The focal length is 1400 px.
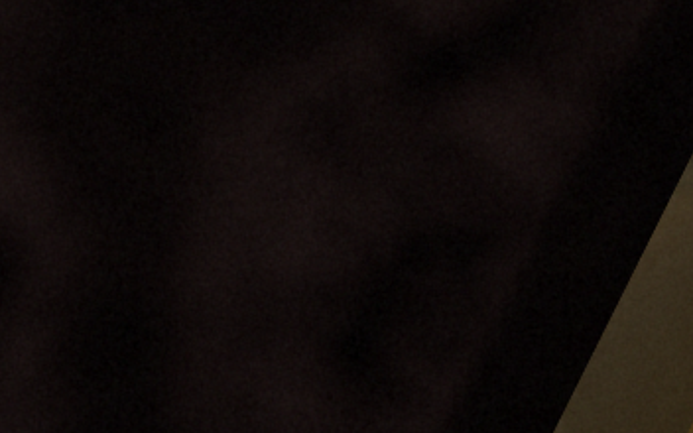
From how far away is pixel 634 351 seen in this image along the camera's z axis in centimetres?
67.8

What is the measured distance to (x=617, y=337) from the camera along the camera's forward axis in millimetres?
711

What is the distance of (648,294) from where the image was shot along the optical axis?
0.702 metres

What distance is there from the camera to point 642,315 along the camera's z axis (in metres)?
0.694
